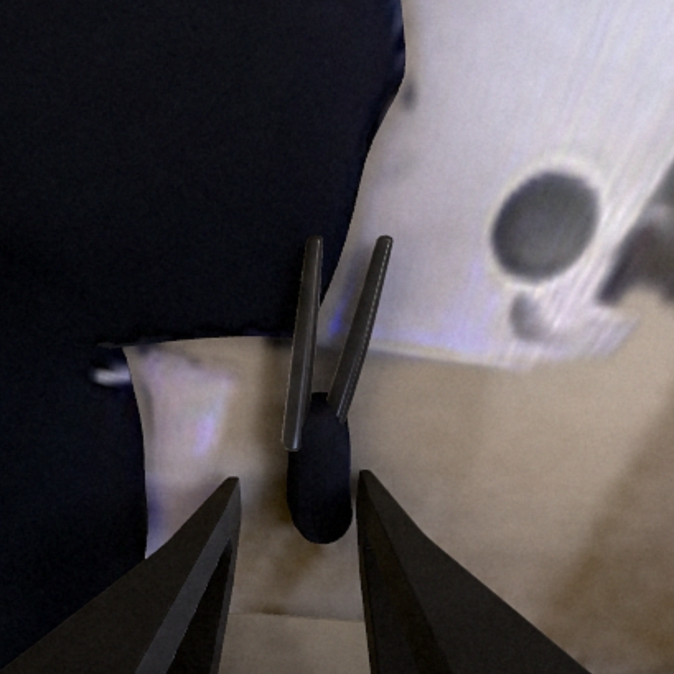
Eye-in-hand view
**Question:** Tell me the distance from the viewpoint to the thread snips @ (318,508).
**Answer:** 98 millimeters

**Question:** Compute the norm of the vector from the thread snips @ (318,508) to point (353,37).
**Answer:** 95 millimeters

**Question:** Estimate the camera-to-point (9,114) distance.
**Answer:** 66 millimeters

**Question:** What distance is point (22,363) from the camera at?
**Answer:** 85 millimeters

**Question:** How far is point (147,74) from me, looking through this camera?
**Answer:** 68 millimeters

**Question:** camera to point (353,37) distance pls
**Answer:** 75 millimeters

